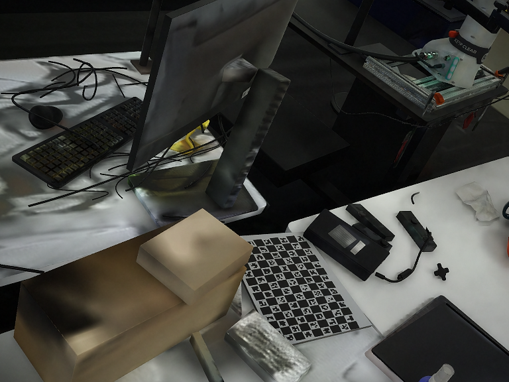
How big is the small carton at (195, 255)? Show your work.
Physical size ≈ 13.7 cm
Opposite edges: (173, 225), (217, 284)
Apparent size = √((217 − 173)² + (284 − 225)²) = 74 px
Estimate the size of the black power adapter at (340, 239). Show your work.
Physical size ≈ 18.7 cm
Opposite edges: (313, 220), (378, 267)
Apparent size = √((378 − 313)² + (267 − 220)²) = 80 px
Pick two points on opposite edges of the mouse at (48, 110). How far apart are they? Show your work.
Physical size ≈ 6.9 cm
Opposite edges: (35, 105), (62, 117)
Apparent size = √((62 − 35)² + (117 − 105)²) = 30 px
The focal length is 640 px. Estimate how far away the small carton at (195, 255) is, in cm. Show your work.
Distance = focal length × physical size ÷ apparent size = 640 × 13.7 ÷ 74 = 118.5 cm
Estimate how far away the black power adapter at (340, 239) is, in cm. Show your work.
Distance = focal length × physical size ÷ apparent size = 640 × 18.7 ÷ 80 = 149.6 cm
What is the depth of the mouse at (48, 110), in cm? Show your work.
Distance = focal length × physical size ÷ apparent size = 640 × 6.9 ÷ 30 = 147.2 cm
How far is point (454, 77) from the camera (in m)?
2.050
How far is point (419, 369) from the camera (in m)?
1.286
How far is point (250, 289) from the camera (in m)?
1.337
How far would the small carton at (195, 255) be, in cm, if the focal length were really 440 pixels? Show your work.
Distance = focal length × physical size ÷ apparent size = 440 × 13.7 ÷ 74 = 81.5 cm
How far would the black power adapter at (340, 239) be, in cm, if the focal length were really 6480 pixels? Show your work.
Distance = focal length × physical size ÷ apparent size = 6480 × 18.7 ÷ 80 = 1514.7 cm
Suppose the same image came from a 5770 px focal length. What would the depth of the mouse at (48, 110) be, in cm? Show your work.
Distance = focal length × physical size ÷ apparent size = 5770 × 6.9 ÷ 30 = 1327.1 cm
